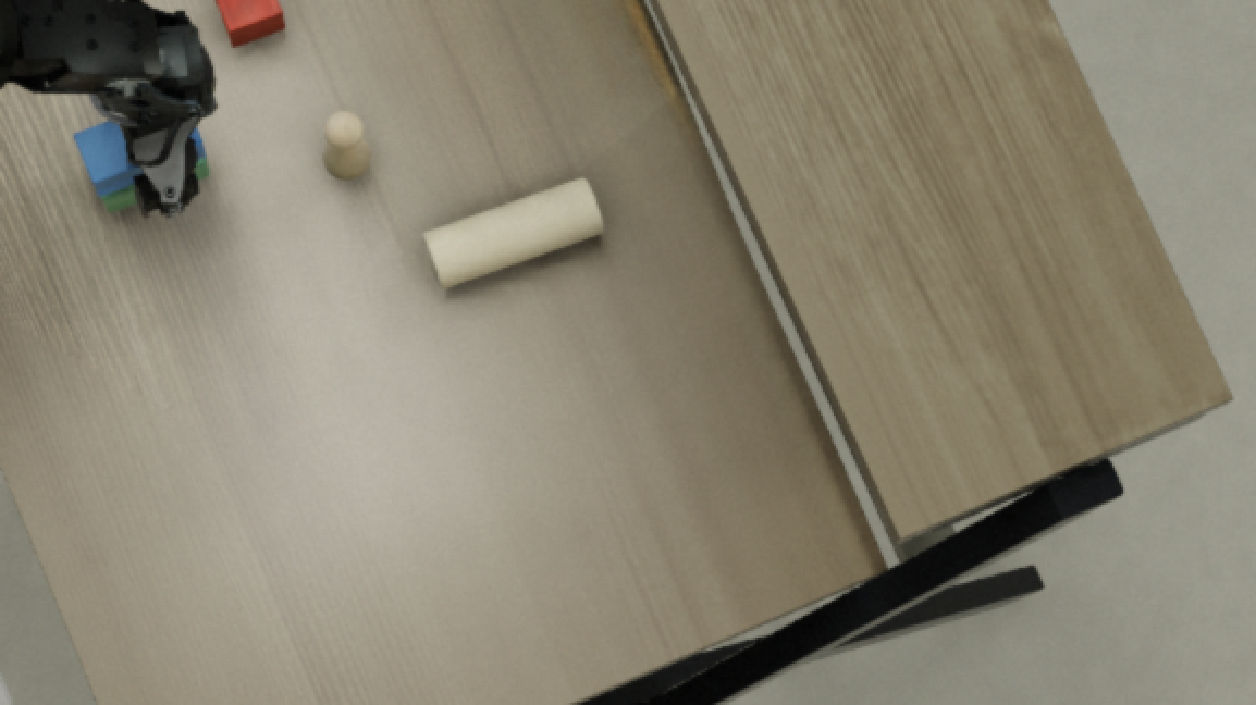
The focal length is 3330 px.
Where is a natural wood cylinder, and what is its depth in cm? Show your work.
Location: (512, 236)
Opposite edges: (429, 262), (596, 204)
Size in the image = sqrt((596 - 429)**2 + (262 - 204)**2) = 177 px
Physical size ~ 9.1 cm
Distance = focal length * physical size / size in the image = 3330 * 9.1 / 177 = 171.2 cm
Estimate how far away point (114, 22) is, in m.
1.50
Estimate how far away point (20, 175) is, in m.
1.73
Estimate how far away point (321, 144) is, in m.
1.75
